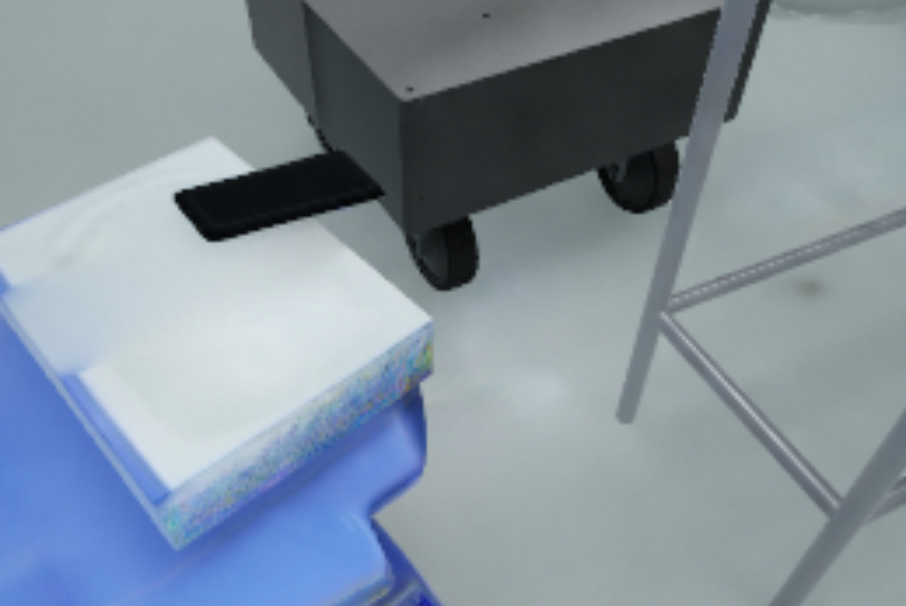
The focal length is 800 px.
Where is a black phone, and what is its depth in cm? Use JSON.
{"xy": [257, 201], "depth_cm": 59.2}
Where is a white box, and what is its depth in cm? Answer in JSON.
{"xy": [180, 313], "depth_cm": 52.6}
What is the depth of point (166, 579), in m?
0.47
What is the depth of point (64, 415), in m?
0.56
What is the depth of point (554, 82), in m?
0.95
